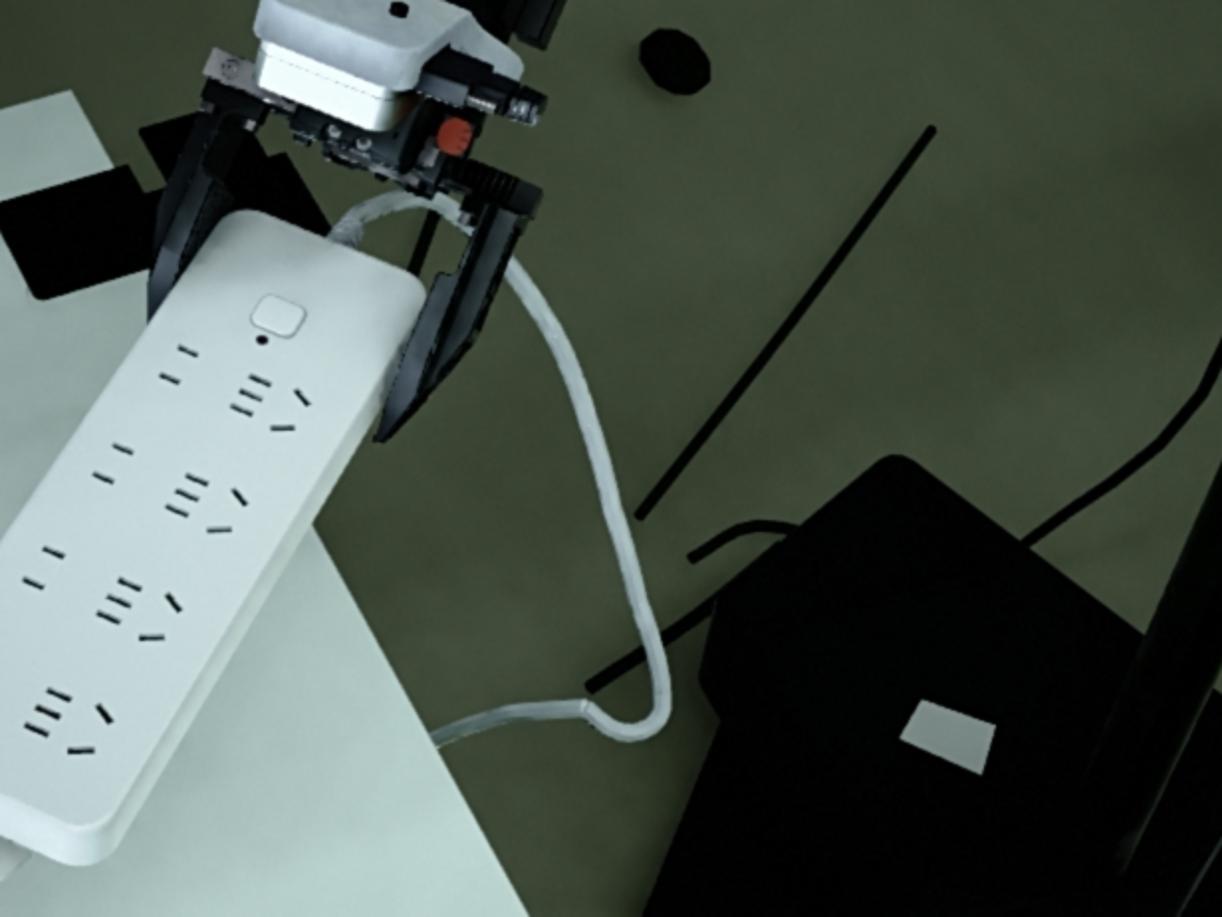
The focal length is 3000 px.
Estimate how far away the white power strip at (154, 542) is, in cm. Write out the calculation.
Physical size ≈ 7.1 cm
Endpoints: (47, 471), (257, 611)
Size in the image = √((257 - 47)² + (611 - 471)²) = 252 px
Distance = focal length · physical size / size in the image = 3000 · 7.1 / 252 = 84.5 cm
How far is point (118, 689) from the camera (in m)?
0.793
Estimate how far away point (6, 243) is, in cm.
103.4
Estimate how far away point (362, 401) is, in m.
0.862
